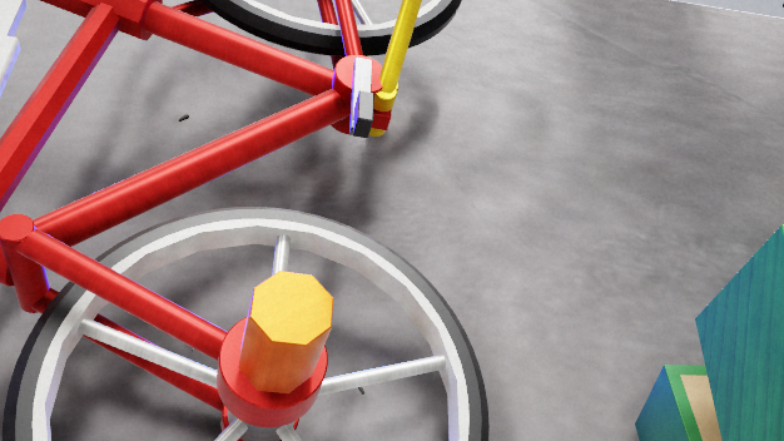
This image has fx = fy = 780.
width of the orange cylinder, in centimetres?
Approx. 1.4 cm.

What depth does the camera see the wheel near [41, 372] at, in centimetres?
Approx. 15.5 cm.

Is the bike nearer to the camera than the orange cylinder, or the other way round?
The orange cylinder.

